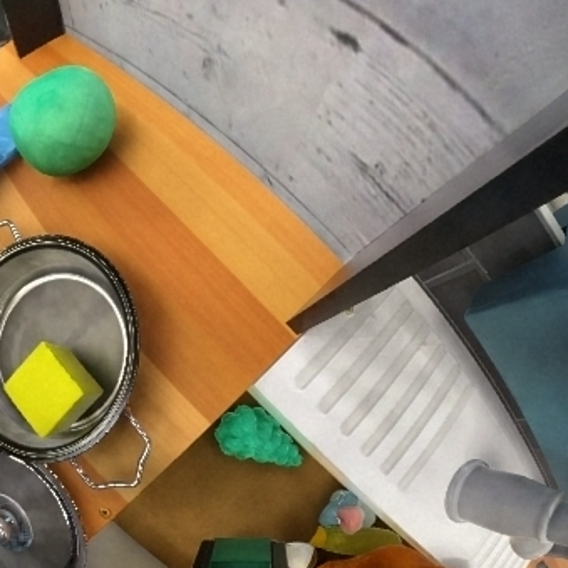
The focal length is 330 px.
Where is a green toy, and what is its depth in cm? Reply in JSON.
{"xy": [248, 428], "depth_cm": 21.8}
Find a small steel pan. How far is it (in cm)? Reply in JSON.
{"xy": [87, 305], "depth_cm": 14.7}
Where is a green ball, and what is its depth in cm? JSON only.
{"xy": [77, 104], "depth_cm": 11.0}
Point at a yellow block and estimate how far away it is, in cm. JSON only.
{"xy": [67, 392], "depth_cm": 11.1}
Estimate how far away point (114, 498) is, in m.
0.136
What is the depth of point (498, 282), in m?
0.120
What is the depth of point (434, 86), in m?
0.068
